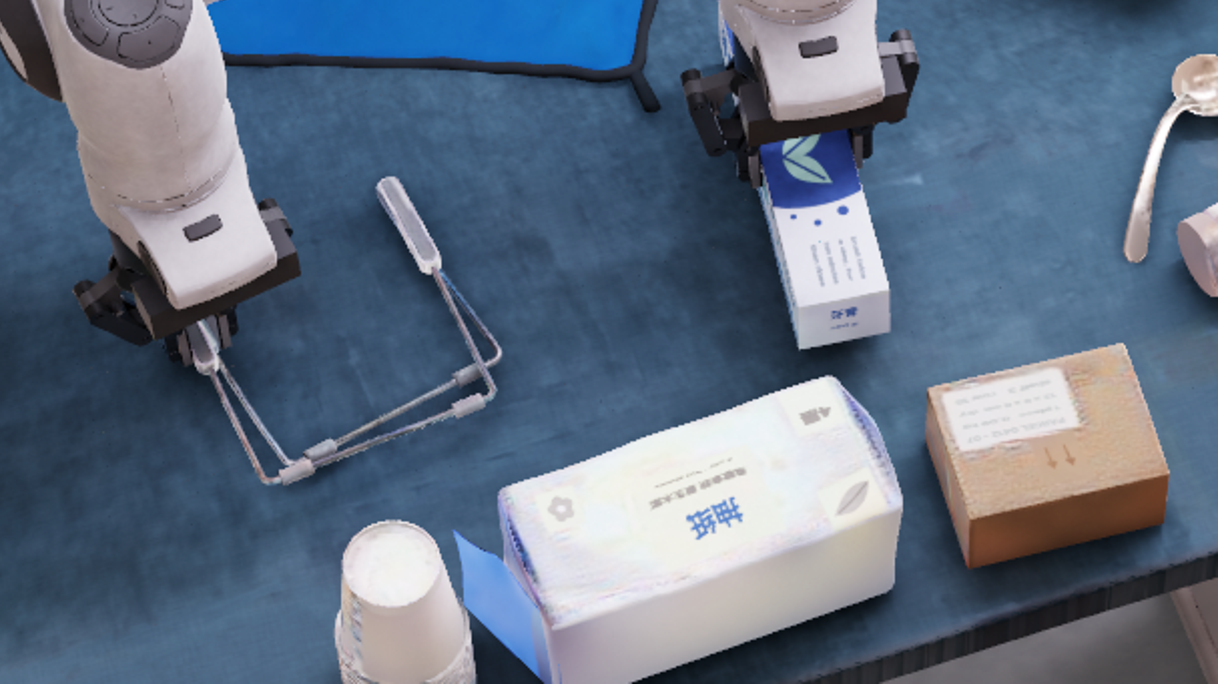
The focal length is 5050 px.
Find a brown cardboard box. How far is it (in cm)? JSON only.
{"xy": [1054, 420], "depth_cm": 285.0}
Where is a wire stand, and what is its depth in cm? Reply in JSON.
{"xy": [422, 251], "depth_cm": 298.2}
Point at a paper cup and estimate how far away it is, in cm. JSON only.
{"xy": [380, 604], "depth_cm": 272.7}
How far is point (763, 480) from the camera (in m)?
2.793
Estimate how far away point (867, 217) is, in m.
2.930
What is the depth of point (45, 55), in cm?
273.7
